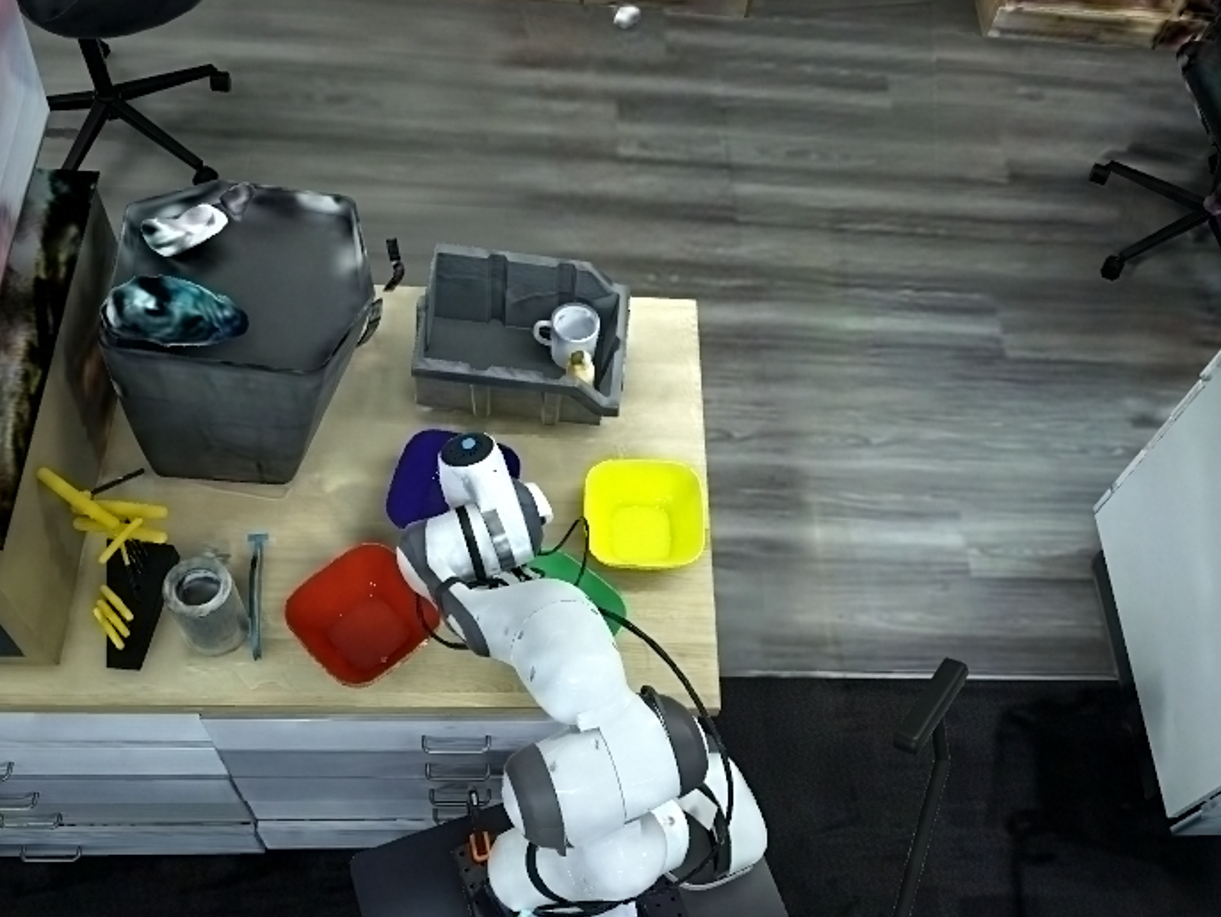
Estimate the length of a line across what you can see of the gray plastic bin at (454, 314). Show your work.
True size ≈ 35.5 cm
Edges: (416, 324), (626, 351)
Apparent size = √((626 - 416)² + (351 - 324)²) = 212 px
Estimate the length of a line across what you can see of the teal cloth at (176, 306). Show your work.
True size ≈ 10.4 cm
Edges: (170, 345), (181, 279)
Apparent size = √((181 - 170)² + (345 - 279)²) = 67 px
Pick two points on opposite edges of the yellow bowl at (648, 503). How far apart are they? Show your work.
True size ≈ 18.2 cm
Edges: (644, 459), (644, 568)
Apparent size = 568 - 459 = 109 px
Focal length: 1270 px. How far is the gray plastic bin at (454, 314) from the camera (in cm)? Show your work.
Depth = focal length · true size / apparent size = 1270 · 35.5 / 212 = 212.7 cm
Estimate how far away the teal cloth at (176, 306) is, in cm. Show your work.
Depth = focal length · true size / apparent size = 1270 · 10.4 / 67 = 197.1 cm
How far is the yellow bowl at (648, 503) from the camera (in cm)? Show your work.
Depth = focal length · true size / apparent size = 1270 · 18.2 / 109 = 212.1 cm
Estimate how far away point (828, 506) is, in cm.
325.4
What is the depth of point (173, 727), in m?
2.004
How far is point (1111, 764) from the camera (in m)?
2.992
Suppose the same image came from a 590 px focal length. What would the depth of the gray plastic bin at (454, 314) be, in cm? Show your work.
Depth = focal length · true size / apparent size = 590 · 35.5 / 212 = 98.8 cm
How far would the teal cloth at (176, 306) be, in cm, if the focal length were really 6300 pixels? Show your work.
Depth = focal length · true size / apparent size = 6300 · 10.4 / 67 = 977.9 cm
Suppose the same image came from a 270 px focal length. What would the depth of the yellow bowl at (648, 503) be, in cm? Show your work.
Depth = focal length · true size / apparent size = 270 · 18.2 / 109 = 45.1 cm
